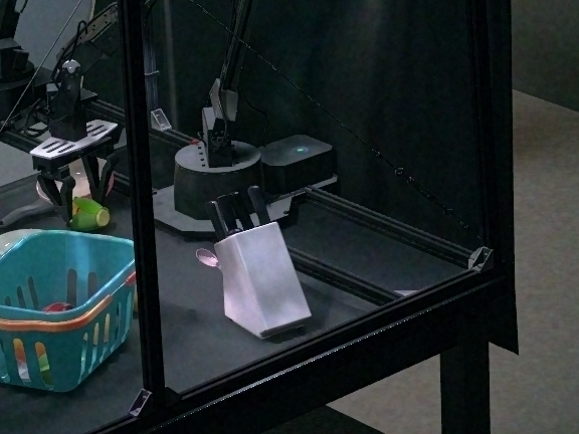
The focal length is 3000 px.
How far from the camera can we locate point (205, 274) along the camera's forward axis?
163.64 inches

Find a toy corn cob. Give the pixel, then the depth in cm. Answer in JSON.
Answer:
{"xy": [91, 210], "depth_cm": 428.3}

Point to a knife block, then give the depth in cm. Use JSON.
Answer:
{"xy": [256, 289], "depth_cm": 394.0}

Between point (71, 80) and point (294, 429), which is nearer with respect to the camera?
point (71, 80)

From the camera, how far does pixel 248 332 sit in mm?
3985

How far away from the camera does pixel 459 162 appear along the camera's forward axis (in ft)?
13.514

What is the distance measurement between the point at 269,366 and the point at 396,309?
223 mm

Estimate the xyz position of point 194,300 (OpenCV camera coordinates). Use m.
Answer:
(-0.129, 0.114, 4.081)

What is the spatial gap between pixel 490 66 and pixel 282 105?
0.513 m

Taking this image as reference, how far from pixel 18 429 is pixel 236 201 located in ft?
1.462

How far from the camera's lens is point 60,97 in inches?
165.61

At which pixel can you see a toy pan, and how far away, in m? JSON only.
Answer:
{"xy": [40, 207], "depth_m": 4.352}

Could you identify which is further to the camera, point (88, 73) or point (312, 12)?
point (88, 73)

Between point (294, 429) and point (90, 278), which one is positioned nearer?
point (90, 278)

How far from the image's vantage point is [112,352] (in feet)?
12.885

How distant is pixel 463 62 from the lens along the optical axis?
405.2 cm

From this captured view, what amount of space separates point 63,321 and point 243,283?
0.998 feet

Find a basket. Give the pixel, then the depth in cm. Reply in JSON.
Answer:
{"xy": [64, 350], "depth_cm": 379.3}

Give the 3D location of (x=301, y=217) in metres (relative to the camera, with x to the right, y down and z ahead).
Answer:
(0.017, 0.001, 4.326)

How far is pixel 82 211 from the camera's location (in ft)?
14.066

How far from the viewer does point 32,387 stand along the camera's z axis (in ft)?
12.624
